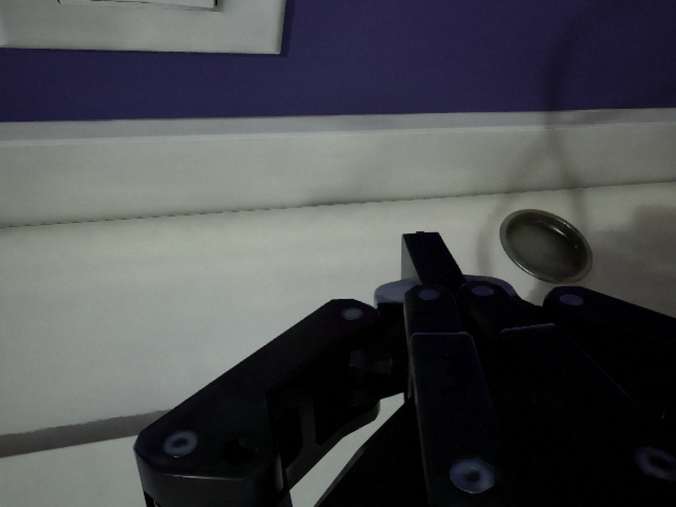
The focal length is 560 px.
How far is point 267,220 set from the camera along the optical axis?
1.106 feet

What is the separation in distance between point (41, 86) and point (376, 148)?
6.88 inches

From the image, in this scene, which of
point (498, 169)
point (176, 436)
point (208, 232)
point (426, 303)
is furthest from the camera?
point (498, 169)

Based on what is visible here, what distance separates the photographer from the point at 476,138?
1.113ft

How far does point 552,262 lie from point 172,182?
243 millimetres

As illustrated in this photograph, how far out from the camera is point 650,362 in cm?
11.7

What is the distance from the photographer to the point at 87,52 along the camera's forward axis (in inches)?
10.04

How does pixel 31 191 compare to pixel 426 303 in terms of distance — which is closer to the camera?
pixel 426 303

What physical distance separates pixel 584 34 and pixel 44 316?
1.073 ft

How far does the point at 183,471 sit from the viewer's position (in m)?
0.082

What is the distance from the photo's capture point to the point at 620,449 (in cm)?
7.8

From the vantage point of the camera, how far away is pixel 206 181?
31.3 centimetres

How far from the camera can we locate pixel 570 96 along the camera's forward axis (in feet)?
1.158

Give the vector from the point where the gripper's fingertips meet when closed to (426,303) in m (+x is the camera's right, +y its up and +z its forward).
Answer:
(-0.005, -0.008, -0.050)

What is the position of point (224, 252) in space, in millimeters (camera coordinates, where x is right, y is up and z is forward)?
(-65, 0, 316)

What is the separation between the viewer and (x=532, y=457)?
86 millimetres

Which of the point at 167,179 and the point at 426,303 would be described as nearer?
the point at 426,303

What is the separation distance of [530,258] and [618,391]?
0.287m

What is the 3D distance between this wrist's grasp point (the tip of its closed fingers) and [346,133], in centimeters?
15.6

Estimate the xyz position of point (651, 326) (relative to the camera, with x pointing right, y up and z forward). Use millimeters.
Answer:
(63, -15, 113)

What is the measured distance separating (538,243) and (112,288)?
0.266 metres

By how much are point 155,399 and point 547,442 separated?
0.209m

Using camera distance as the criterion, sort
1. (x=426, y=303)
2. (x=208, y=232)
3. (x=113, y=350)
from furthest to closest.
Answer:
(x=208, y=232) → (x=113, y=350) → (x=426, y=303)

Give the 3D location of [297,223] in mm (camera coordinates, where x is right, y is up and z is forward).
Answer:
(-25, 18, 340)

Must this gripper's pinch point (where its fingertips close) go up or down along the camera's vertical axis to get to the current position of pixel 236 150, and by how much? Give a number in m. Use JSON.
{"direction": "up", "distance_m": 0.059}

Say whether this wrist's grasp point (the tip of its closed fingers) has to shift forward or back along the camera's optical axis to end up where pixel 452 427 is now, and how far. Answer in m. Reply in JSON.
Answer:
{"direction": "back", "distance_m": 0.092}

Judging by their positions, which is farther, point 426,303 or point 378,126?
point 378,126
